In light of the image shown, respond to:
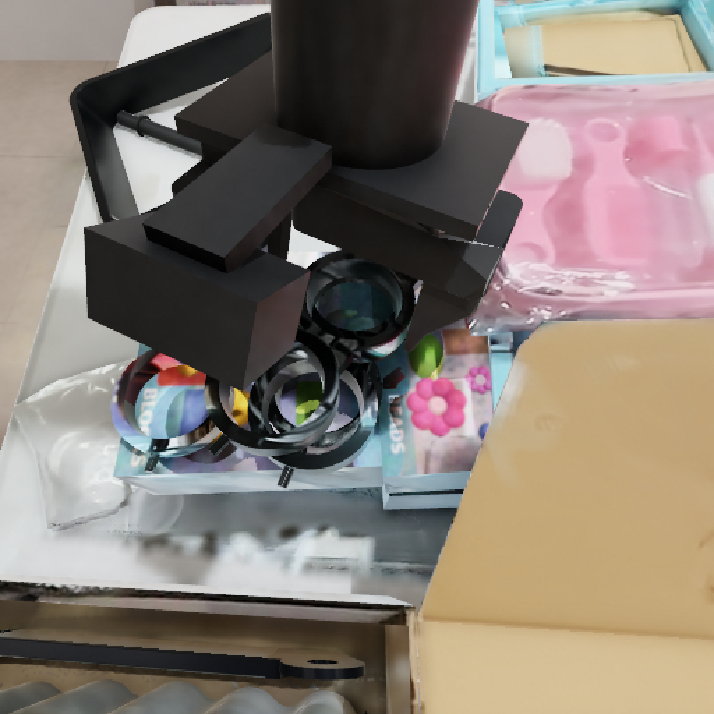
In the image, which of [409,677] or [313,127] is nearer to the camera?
[313,127]

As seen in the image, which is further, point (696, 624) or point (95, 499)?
point (95, 499)

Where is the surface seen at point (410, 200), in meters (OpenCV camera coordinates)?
(0.015, -0.045, 0.133)

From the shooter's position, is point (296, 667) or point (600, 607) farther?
point (296, 667)

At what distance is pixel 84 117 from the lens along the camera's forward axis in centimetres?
44.5

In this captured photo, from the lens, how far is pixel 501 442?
169 millimetres

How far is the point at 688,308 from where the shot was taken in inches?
8.27

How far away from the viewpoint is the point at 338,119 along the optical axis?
0.422 ft

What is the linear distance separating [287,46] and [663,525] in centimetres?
19.8

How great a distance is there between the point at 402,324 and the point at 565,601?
5.11 inches

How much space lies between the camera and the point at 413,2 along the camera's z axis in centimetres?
10.6

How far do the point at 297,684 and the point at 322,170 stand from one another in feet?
0.965

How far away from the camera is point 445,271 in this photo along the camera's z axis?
14.9cm

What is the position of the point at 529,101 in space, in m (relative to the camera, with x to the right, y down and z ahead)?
(0.106, -0.157, 0.285)

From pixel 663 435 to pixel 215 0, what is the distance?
148.9 centimetres

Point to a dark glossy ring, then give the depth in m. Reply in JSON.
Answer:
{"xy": [356, 445], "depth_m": 0.204}

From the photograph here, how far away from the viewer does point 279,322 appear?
10.5 centimetres

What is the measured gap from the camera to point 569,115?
0.909 feet
